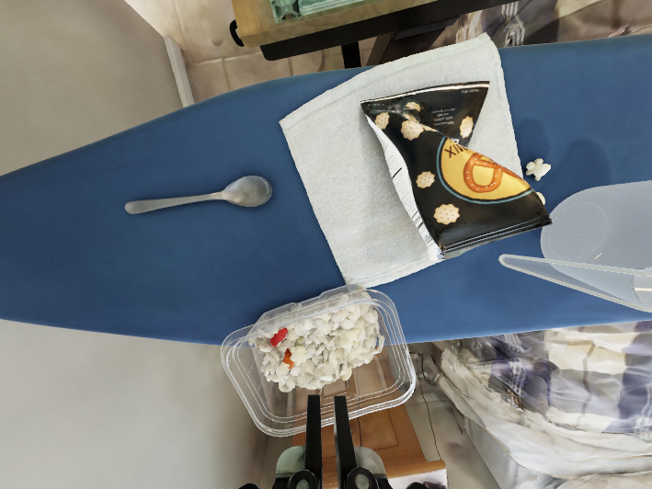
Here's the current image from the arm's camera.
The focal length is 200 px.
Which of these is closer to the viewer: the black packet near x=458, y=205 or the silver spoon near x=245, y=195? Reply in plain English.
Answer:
That would be the black packet.
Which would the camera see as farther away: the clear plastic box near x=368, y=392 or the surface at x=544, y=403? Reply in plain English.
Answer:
The surface at x=544, y=403 sits farther back.
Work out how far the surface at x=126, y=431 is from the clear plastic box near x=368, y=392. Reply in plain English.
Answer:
Around 67.0 centimeters.
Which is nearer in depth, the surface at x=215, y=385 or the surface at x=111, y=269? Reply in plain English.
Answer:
The surface at x=111, y=269, I think.
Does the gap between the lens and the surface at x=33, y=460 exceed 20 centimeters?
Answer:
yes
